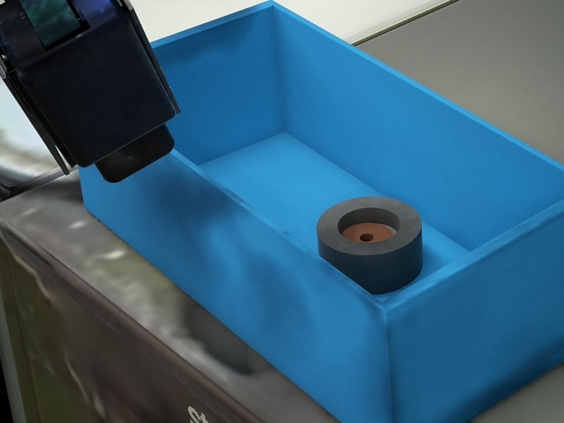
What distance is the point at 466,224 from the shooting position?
0.583 metres

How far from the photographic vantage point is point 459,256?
1.917ft

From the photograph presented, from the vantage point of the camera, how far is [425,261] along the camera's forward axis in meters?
0.584

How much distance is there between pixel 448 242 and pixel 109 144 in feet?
0.601

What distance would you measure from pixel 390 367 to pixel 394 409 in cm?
1.4

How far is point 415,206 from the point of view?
23.76 inches

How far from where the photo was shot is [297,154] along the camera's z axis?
644 mm

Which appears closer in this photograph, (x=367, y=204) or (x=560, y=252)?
(x=560, y=252)

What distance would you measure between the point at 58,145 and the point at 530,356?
16.7 centimetres

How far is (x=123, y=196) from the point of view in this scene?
597mm

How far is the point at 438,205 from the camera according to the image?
0.592m

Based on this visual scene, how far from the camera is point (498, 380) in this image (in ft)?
1.713

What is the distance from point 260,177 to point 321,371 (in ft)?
0.414

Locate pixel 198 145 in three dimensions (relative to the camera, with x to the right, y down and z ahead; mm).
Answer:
(-29, -23, 639)

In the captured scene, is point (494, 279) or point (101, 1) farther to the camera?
point (494, 279)

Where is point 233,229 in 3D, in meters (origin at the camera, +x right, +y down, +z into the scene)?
(-0.014, 0.005, 0.538)

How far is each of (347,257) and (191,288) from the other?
5.2 cm

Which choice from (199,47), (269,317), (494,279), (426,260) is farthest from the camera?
(199,47)

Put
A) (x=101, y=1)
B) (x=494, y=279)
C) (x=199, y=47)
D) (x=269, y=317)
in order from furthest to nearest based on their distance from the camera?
(x=199, y=47)
(x=269, y=317)
(x=494, y=279)
(x=101, y=1)

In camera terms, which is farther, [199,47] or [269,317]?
[199,47]

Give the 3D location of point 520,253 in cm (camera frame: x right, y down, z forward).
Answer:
(6.6, 1.2, 50.7)

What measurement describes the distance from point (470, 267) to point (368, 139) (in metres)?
0.126

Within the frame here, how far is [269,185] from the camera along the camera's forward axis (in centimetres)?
62.9
